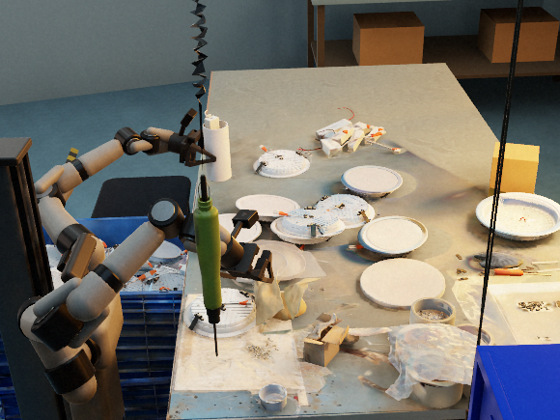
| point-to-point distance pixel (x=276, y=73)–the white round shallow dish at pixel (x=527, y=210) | 1.42 m |
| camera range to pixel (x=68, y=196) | 2.14 m |
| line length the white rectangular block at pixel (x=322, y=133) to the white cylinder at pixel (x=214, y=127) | 0.55 m |
